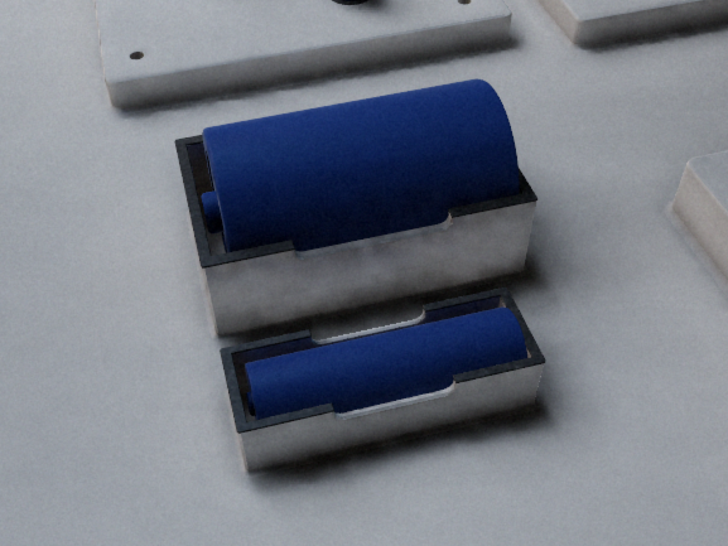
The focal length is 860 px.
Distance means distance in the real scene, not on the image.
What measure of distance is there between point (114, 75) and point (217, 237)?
6.0cm

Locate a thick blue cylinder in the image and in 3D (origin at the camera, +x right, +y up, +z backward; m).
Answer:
(268, 196), at (-0.018, 0.014, -0.157)

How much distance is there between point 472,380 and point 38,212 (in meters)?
0.111

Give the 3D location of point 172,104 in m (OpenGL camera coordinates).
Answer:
(-0.050, 0.044, -0.224)

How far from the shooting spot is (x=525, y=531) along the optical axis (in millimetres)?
141

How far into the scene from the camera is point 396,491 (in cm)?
14.7

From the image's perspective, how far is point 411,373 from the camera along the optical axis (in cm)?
14.8

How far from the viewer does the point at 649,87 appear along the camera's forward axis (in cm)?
22.7

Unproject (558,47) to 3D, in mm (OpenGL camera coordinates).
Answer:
(53, 62, -240)

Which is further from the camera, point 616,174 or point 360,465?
point 616,174

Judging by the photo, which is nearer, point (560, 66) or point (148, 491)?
point (148, 491)

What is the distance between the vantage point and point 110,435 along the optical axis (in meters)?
0.154

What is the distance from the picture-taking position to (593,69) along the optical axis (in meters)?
0.233

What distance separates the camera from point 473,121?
165mm

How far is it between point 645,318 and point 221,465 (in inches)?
3.48

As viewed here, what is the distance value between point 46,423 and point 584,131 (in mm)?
142

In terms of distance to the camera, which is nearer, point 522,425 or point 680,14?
point 522,425

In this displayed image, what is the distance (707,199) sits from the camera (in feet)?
0.590
